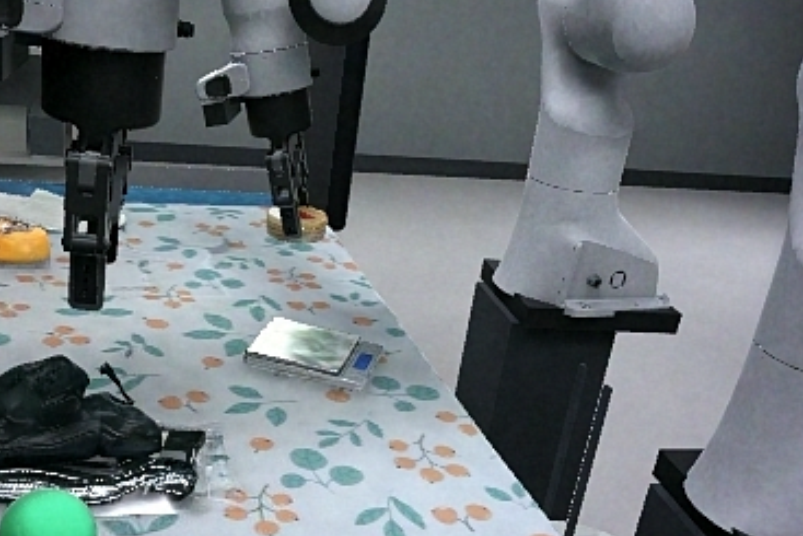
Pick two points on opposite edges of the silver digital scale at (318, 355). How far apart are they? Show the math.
Physical size ~ 12.4 cm
Edge pixels: (255, 339), (373, 367)
Size in pixels = sqrt((373 - 255)**2 + (367 - 339)**2) = 121 px
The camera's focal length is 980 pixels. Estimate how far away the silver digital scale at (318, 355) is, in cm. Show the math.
Distance from the camera = focal length * physical size / size in pixels = 980 * 12.4 / 121 = 100.4 cm
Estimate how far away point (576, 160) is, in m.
1.133
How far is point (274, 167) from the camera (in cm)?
110.1
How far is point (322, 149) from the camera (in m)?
2.264
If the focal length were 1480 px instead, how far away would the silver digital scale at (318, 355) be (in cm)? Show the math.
Distance from the camera = focal length * physical size / size in pixels = 1480 * 12.4 / 121 = 151.7 cm
